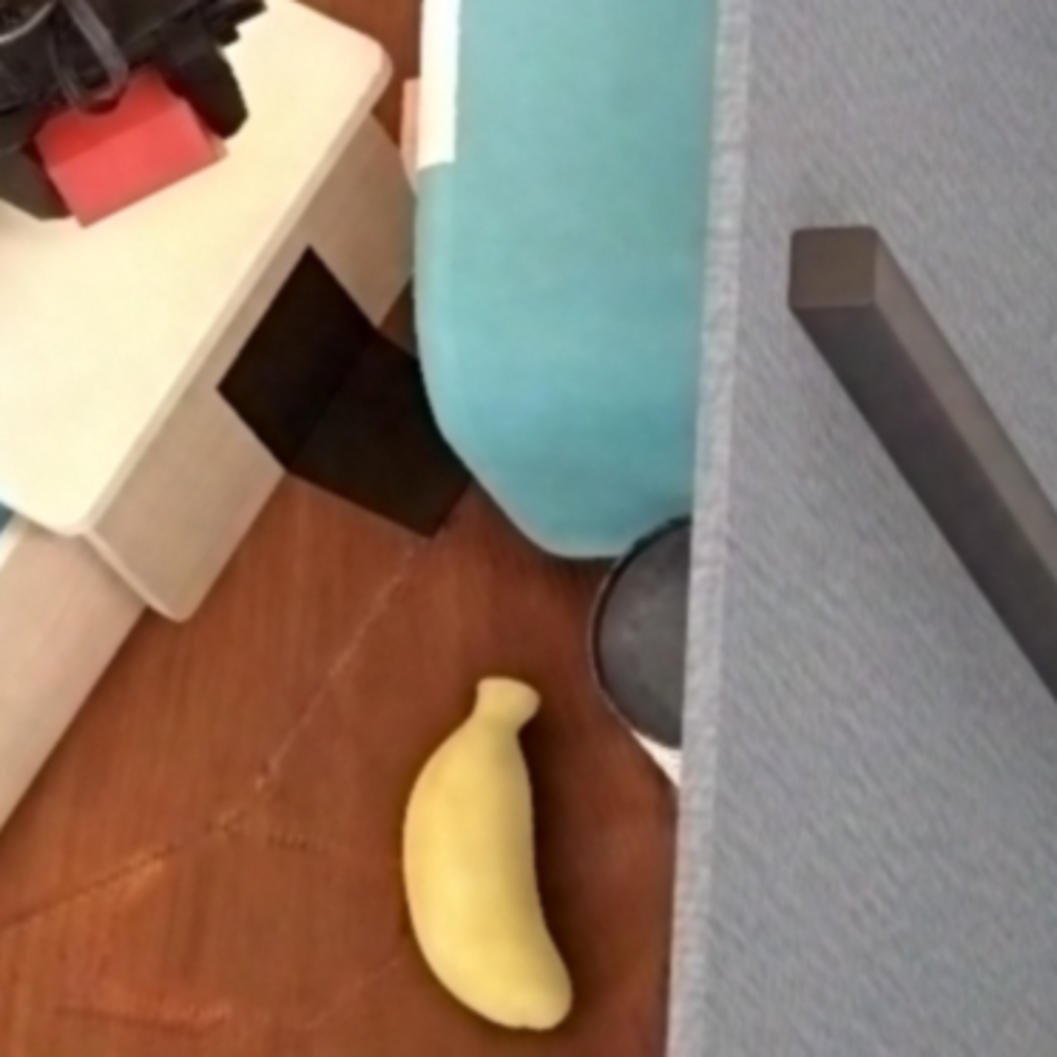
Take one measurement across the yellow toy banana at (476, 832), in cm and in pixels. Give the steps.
Actual span ≈ 8.0 cm
Edge pixels: (465, 725), (497, 1022)
Apparent span = √((497 - 465)² + (1022 - 725)²) = 299 px
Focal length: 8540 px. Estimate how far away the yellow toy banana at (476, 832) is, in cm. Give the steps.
Depth = focal length · actual span / apparent span = 8540 · 8.0 / 299 = 228.5 cm
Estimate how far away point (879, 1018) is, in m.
2.054
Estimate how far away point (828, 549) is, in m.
2.034
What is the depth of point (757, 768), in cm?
195.7
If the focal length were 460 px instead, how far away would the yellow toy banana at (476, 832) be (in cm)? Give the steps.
Depth = focal length · actual span / apparent span = 460 · 8.0 / 299 = 12.3 cm
